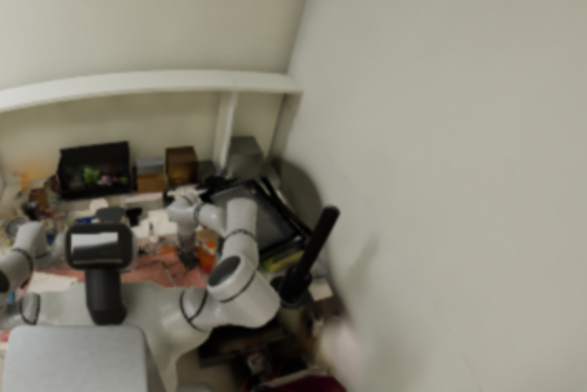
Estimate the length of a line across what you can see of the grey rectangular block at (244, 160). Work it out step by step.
Physical span ≈ 20.0 cm
Opposite edges: (242, 177), (248, 136)
Span in pixels = √((248 - 242)² + (177 - 136)²) = 41 px
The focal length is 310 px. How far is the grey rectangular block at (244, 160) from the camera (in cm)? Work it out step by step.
Depth = focal length × physical span / span in pixels = 310 × 20.0 / 41 = 151.2 cm
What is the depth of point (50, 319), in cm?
42.9
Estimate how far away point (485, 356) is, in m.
0.57
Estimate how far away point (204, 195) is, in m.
1.18
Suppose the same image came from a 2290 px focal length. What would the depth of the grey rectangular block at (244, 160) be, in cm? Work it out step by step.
Depth = focal length × physical span / span in pixels = 2290 × 20.0 / 41 = 1117.1 cm
